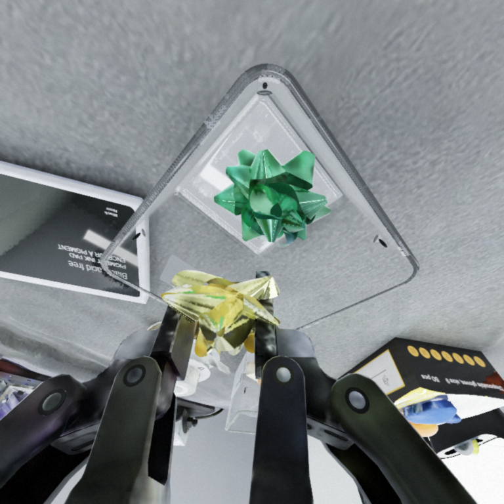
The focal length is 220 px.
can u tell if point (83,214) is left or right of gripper left
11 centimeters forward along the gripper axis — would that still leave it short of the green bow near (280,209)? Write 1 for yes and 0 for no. 0
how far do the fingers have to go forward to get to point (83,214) 6.1 centimeters
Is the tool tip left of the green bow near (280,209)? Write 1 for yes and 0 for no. 1
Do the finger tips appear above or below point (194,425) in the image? above
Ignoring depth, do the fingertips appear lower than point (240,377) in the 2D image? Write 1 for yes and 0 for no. 0
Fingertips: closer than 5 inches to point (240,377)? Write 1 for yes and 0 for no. 0
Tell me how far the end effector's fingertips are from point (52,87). 14.2 centimeters
